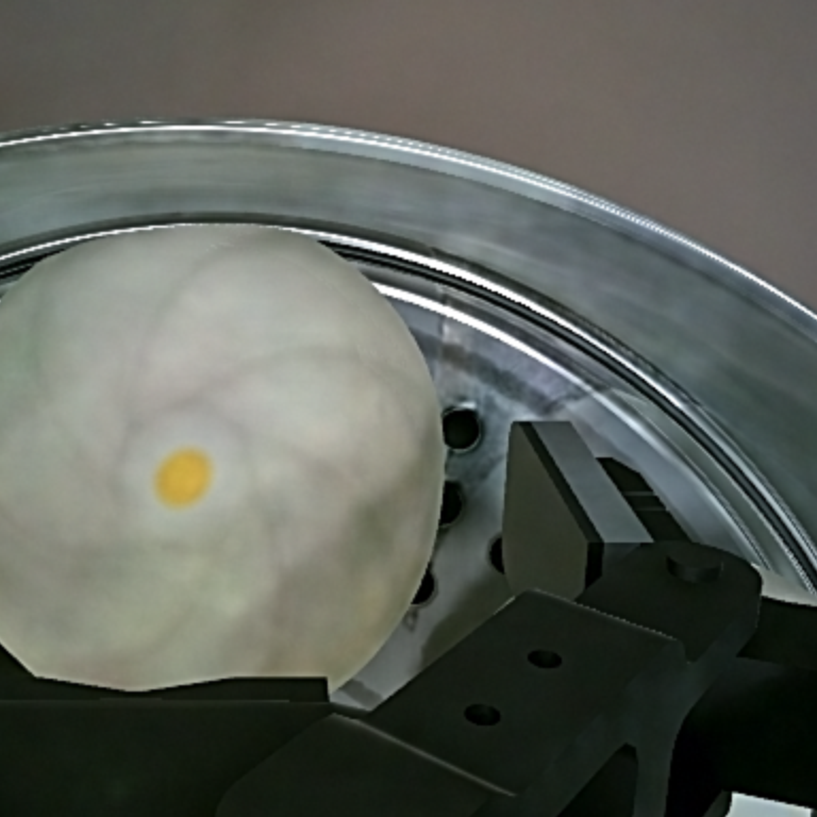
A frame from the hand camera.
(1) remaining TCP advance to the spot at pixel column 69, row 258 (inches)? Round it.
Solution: 1 inch
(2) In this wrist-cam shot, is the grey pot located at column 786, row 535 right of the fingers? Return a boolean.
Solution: true
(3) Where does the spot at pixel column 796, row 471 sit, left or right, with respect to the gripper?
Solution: right
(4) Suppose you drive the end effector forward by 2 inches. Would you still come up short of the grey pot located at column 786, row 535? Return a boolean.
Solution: false
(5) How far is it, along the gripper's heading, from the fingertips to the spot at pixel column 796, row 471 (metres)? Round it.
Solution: 0.02 metres
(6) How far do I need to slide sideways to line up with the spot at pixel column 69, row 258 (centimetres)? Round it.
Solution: 2 centimetres to the left
